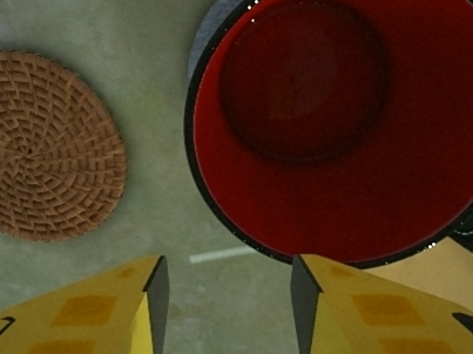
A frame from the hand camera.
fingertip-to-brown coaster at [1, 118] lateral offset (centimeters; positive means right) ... -11.5
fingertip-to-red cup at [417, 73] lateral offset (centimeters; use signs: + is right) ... 7.3
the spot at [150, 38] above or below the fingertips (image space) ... above
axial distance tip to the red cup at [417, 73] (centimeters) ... 7.2
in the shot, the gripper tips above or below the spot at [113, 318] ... above
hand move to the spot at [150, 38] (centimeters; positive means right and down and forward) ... [-3.6, -3.3, 11.9]
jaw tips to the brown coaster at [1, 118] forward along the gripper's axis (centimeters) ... 10.9
